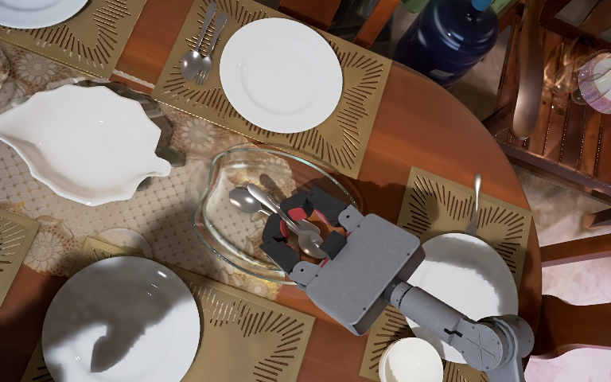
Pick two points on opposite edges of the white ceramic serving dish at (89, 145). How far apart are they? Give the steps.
Actual size: about 23.7 cm
Opposite edges: (52, 90), (120, 200)
Apparent size = sqrt((120 - 52)^2 + (200 - 90)^2) = 129 px
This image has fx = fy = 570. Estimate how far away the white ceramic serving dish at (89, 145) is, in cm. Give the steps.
Depth = focal length * actual size / apparent size = 570 * 23.7 / 129 = 104.7 cm
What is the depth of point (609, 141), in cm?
189.4
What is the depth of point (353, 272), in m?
0.892
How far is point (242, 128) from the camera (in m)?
1.150
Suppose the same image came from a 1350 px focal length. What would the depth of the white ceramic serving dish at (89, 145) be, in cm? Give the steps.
Depth = focal length * actual size / apparent size = 1350 * 23.7 / 129 = 248.0 cm
